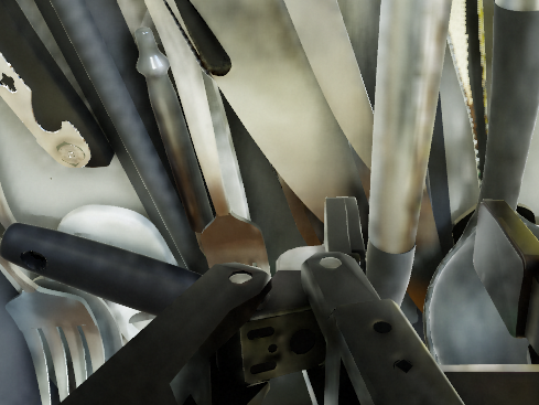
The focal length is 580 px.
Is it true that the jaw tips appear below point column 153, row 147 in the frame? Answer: yes
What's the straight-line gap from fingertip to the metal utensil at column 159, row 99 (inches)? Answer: 4.2 in
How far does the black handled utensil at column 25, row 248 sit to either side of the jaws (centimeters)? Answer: left by 15.1 cm
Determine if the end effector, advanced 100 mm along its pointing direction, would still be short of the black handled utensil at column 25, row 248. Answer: no
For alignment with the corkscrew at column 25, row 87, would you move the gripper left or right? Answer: left
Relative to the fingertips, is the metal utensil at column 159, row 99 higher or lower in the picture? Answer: higher
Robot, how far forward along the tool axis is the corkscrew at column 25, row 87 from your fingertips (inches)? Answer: 2.2 in
